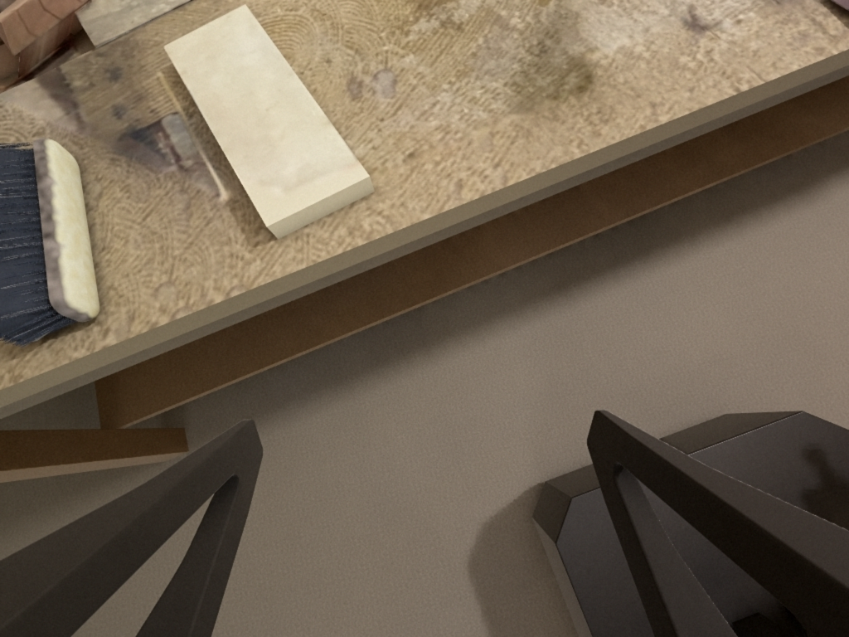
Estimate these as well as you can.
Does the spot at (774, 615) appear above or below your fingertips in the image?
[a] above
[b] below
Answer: b
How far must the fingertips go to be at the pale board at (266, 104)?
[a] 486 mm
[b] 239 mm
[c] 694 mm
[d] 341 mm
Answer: d
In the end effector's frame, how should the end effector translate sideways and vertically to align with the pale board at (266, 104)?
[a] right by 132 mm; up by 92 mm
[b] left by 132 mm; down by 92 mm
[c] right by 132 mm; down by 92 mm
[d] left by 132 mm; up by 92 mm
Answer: d
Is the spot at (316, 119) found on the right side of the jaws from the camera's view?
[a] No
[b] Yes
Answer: a
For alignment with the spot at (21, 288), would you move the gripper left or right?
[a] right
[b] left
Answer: b
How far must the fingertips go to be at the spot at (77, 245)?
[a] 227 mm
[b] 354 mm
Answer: b
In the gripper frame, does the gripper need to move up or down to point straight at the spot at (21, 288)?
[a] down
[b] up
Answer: a
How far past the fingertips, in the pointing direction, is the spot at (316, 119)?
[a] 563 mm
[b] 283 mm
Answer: b
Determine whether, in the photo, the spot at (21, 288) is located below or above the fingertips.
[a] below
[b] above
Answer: b
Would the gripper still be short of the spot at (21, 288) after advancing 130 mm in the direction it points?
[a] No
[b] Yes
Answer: b
